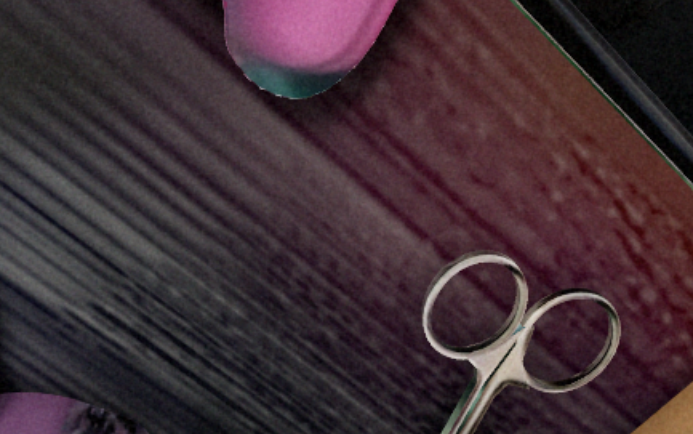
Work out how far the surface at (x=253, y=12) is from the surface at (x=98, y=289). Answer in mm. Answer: approx. 73 mm
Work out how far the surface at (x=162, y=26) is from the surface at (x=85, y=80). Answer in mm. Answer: approx. 18 mm
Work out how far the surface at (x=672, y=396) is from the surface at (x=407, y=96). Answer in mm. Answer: approx. 96 mm
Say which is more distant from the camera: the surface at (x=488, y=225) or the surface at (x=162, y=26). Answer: the surface at (x=488, y=225)
